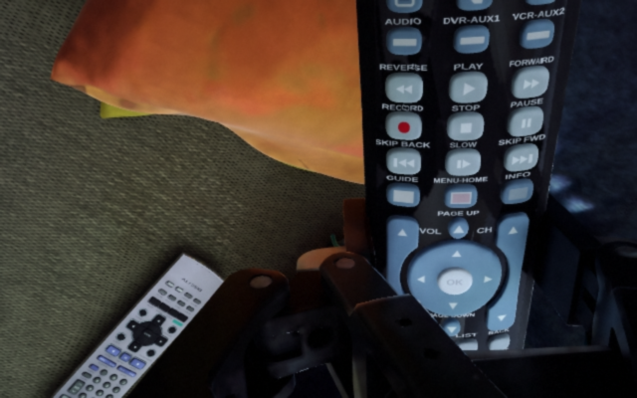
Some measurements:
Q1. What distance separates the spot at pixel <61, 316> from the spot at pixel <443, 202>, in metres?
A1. 0.421 metres.

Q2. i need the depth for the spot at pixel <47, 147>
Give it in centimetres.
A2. 42.4 centimetres.

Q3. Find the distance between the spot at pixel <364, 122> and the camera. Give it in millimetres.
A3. 138 millimetres.

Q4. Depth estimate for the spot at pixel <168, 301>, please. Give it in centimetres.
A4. 48.3 centimetres.

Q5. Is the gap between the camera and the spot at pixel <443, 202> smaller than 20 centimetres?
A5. Yes.

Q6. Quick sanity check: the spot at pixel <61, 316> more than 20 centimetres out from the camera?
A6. Yes.

